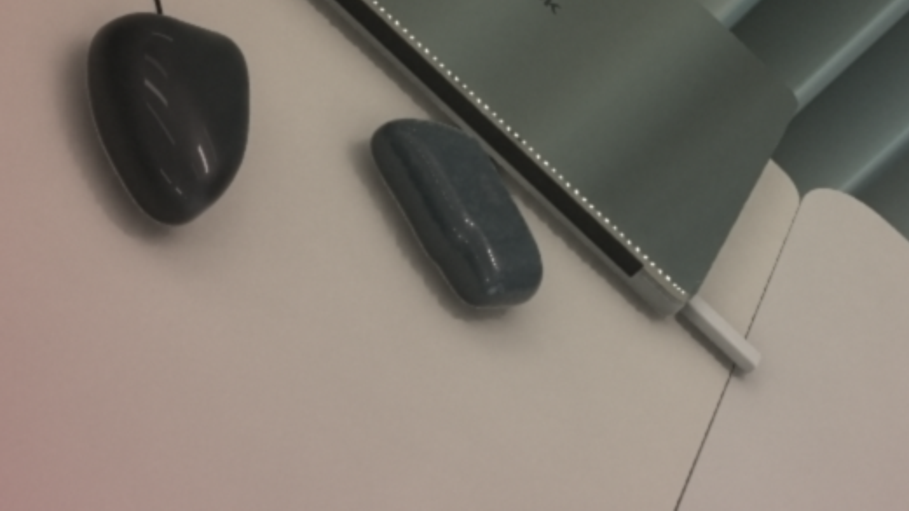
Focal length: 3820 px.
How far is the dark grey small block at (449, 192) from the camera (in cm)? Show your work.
Actual size ≈ 8.4 cm
Edge pixels: (407, 118), (515, 306)
Size in the image = √((515 − 407)² + (306 − 118)²) = 217 px
Distance = focal length × actual size ÷ size in the image = 3820 × 8.4 ÷ 217 = 147.9 cm
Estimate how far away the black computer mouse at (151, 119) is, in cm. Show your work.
Actual size ≈ 5.7 cm
Edge pixels: (92, 119), (249, 119)
Size in the image = 249 − 92 = 157 px
Distance = focal length × actual size ÷ size in the image = 3820 × 5.7 ÷ 157 = 138.7 cm
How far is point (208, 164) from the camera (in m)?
1.344
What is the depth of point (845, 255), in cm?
169.1
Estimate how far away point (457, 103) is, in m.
1.526
